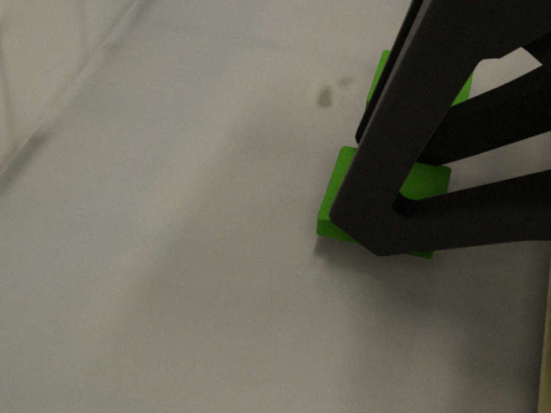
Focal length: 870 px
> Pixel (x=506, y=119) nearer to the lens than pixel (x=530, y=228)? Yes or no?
No
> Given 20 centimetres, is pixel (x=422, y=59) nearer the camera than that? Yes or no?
Yes
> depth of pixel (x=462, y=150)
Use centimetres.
18.7 centimetres
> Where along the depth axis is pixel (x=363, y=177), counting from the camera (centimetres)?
16.0 centimetres
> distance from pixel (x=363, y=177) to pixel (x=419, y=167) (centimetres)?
3.5 centimetres
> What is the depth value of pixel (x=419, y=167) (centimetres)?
19.1 centimetres
